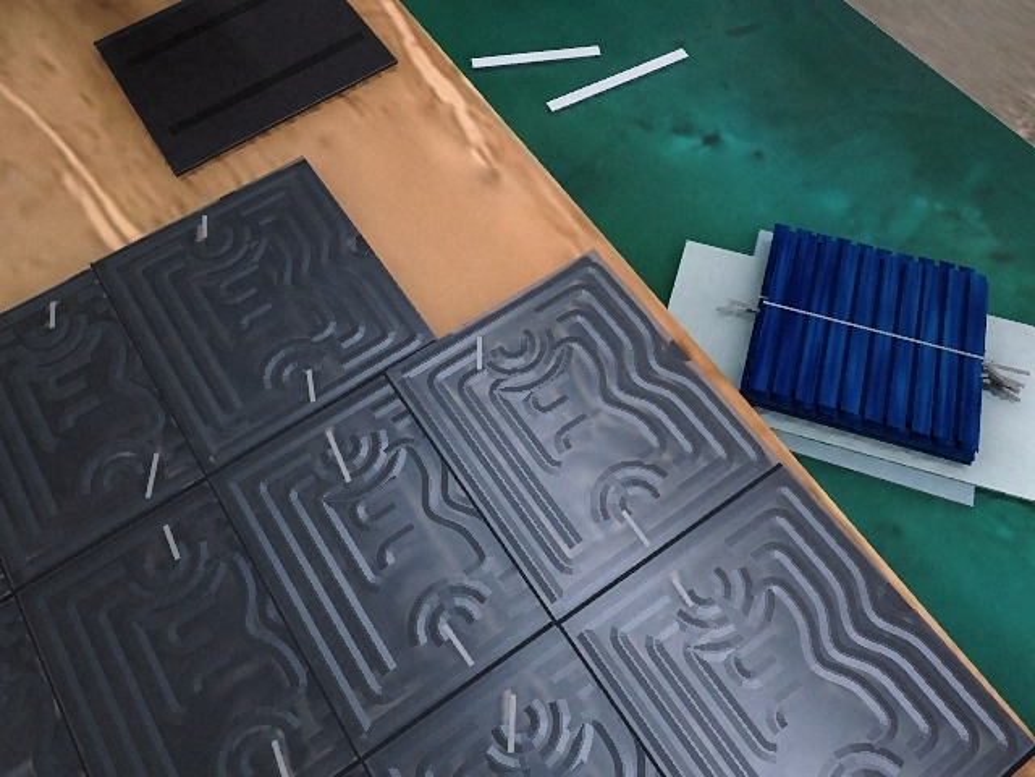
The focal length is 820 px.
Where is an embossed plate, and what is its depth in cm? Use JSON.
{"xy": [574, 397], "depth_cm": 21.4}
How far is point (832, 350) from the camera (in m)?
0.264
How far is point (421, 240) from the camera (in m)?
0.241
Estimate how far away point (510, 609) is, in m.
0.192
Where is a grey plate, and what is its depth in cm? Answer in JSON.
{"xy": [190, 93], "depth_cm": 26.6}
